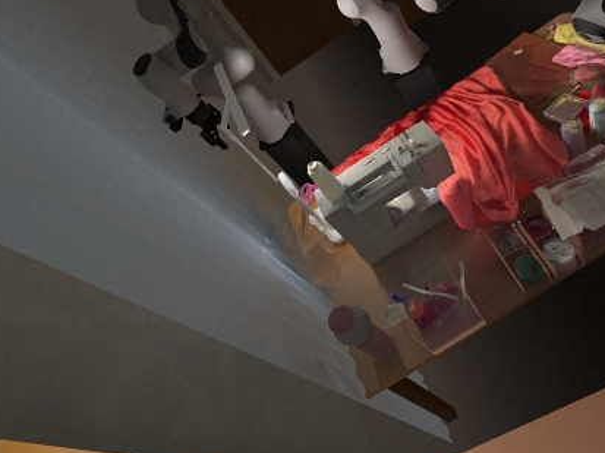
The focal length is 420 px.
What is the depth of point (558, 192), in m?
1.03
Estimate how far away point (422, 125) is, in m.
1.11
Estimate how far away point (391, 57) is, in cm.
153.1
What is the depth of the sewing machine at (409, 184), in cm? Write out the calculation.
Actual span ≈ 35.2 cm
Edge pixels: (338, 232), (450, 158)
Apparent span = sqrt((450 - 338)^2 + (232 - 158)^2) = 134 px
Depth = focal length * actual span / apparent span = 420 * 35.2 / 134 = 110.3 cm
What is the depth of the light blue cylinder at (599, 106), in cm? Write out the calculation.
Actual span ≈ 13.2 cm
Edge pixels: (599, 90), (599, 137)
Apparent span = 137 - 90 = 47 px
Depth = focal length * actual span / apparent span = 420 * 13.2 / 47 = 118.0 cm
